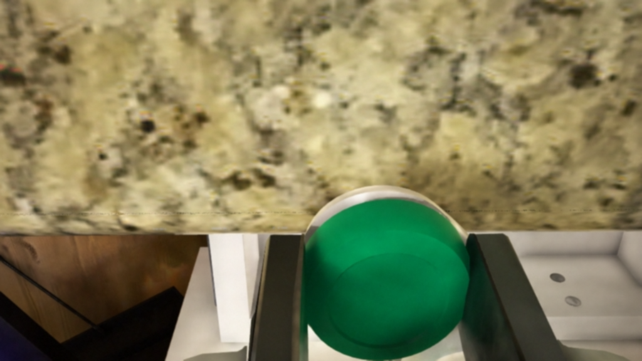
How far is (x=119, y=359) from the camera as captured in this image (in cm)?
114.2

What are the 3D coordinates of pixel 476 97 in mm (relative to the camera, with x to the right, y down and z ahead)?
(44, -24, 163)

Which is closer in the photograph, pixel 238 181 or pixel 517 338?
pixel 517 338

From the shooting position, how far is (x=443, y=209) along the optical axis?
0.181 metres

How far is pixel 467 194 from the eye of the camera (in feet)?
0.586

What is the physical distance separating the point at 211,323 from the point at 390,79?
0.672ft

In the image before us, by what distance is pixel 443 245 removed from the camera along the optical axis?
0.098 metres

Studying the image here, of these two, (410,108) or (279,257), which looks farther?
(410,108)

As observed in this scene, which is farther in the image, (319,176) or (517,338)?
(319,176)

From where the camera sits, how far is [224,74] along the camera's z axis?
0.160m

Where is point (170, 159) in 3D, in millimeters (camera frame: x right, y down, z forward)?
(-45, -6, 172)

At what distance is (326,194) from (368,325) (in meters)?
0.076

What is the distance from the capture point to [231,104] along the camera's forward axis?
164 mm

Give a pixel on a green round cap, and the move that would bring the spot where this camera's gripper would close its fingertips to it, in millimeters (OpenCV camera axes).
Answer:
(355, 286), offset (-6, 0, -8)

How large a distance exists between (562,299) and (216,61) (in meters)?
0.238

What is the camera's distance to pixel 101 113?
165mm

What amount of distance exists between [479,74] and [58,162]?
0.126 meters

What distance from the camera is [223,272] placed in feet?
0.922
